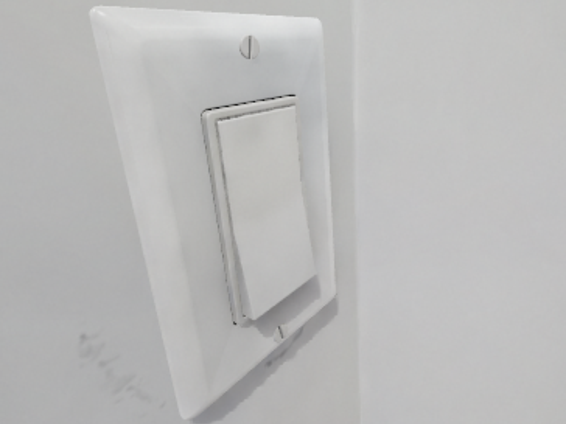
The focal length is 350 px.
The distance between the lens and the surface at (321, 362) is 0.179 metres.
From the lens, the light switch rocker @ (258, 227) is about 0.114 metres away.
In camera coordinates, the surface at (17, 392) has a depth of 0.094 metres.
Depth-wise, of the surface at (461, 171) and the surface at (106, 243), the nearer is the surface at (106, 243).
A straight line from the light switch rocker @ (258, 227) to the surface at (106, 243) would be 0.038 metres long.
